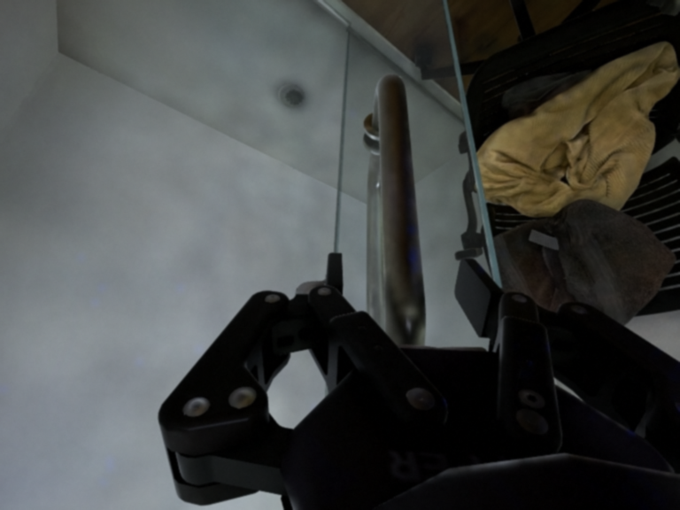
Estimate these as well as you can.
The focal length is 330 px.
### Work out how far the yellow towel at [575, 128] is from the camera's viewpoint.
A: 35.3 cm
B: 16.4 cm
C: 76.2 cm
C

### Distance between pixel [340, 347] and the yellow towel at [575, 128] please
A: 161.2 cm
B: 91.1 cm
B

### Is distance camera to pixel [455, 361] smaller than 15 cm?
A: No
B: Yes
B

### How far is pixel [562, 258] located from pixel [650, 283]?
A: 17.0 cm
B: 28.8 cm
C: 10.1 cm
D: 48.7 cm
A

### Depth estimate for pixel [650, 283], please.
A: 73.2 cm
B: 37.2 cm
A

### Depth-wise, how much farther is pixel [562, 258] than pixel [582, 34]?
A: 10.5 cm
B: 29.5 cm
C: 17.6 cm
C

### how far apart pixel [582, 34] and pixel [276, 307]
A: 115.8 cm
B: 82.1 cm
C: 58.2 cm
D: 41.2 cm
B

### pixel [204, 431] or pixel [276, 307] nearer to camera
A: pixel [276, 307]
B: pixel [204, 431]
B

